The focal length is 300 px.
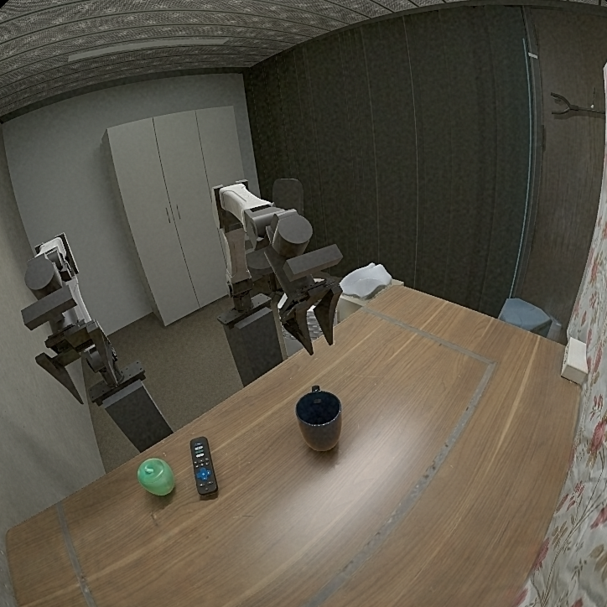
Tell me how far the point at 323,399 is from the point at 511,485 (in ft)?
1.37

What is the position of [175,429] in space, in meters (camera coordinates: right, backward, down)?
(-0.800, -1.610, 0.784)

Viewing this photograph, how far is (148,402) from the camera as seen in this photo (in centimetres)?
77.4

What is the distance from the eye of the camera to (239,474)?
50.1cm

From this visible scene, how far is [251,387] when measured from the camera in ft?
2.33

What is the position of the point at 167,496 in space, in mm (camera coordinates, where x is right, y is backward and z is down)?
(-272, -455, 382)

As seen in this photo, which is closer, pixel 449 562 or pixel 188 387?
pixel 449 562

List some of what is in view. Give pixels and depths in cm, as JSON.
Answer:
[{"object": "black tv remote", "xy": [204, 463], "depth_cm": 50.7}, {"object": "white power socket box", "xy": [575, 362], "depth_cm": 52.5}, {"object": "green apple", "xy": [158, 478], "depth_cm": 42.7}, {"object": "mug", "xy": [319, 416], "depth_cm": 57.6}]

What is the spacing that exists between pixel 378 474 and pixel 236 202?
617 mm

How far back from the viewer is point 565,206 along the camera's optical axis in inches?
49.90

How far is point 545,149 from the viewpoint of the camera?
1.21 m

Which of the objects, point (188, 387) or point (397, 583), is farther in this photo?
point (188, 387)

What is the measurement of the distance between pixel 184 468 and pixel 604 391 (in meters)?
0.81

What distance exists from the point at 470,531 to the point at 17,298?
87.45 inches

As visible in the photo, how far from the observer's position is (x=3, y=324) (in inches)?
35.15

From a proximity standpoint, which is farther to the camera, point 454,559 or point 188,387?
point 188,387

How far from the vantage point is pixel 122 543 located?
352 millimetres

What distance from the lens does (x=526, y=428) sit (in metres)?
0.47
